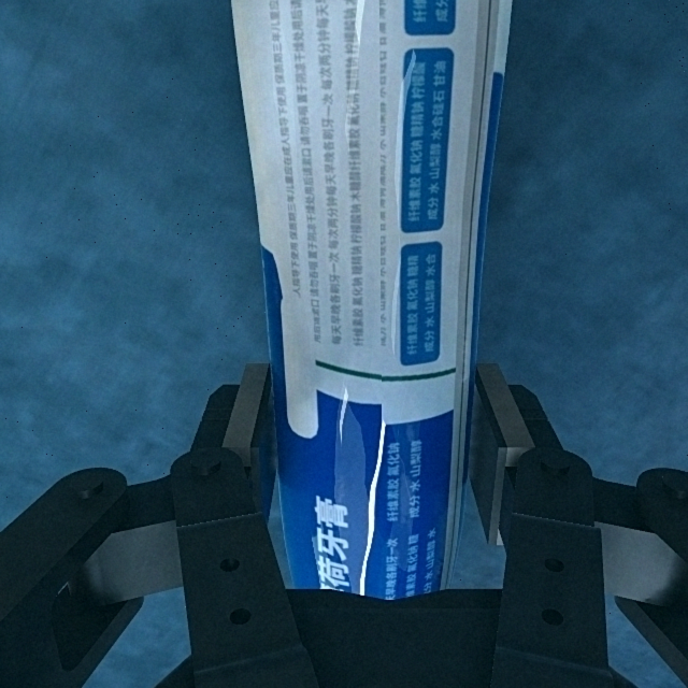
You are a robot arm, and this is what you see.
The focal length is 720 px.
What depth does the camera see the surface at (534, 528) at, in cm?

It's 9.8 cm away.

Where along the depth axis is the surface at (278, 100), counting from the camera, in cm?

It's 12.2 cm away.

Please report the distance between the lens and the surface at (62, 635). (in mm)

I'd estimate 112 mm.

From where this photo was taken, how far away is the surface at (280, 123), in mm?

Its depth is about 124 mm.

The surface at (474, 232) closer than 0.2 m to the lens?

Yes

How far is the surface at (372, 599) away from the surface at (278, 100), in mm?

82 mm or so.

